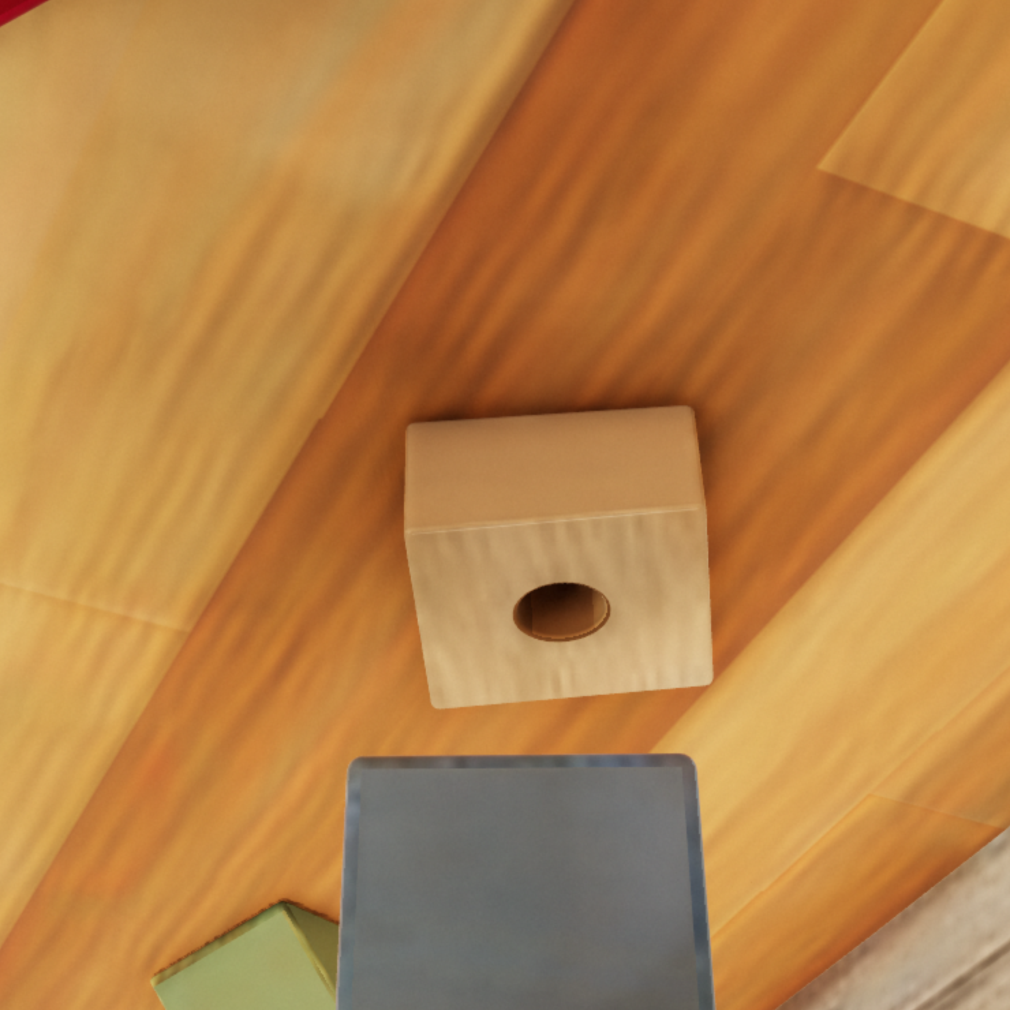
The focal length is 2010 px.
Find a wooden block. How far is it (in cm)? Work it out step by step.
Position in the image: (613, 546)
Edges: (409, 566), (706, 547)
Size in pixels = √((706 - 409)² + (566 - 547)²) = 298 px
Real size ≈ 2.9 cm
Distance = focal length · real size / size in pixels = 2010 · 2.9 / 298 = 19.6 cm
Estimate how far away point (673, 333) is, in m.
0.192
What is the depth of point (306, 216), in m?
0.182
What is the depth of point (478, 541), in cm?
19.1
